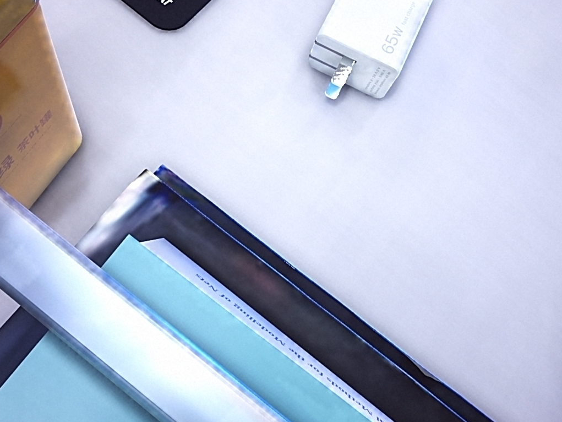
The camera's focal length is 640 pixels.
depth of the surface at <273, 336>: 0.227 meters
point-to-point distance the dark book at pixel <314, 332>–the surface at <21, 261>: 0.111 meters
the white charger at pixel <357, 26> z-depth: 0.303 meters
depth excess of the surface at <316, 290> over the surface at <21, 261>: 0.087 meters
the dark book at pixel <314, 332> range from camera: 0.241 meters
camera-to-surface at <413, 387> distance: 0.242 meters
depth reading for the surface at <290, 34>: 0.333 meters
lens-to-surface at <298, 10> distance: 0.338 meters
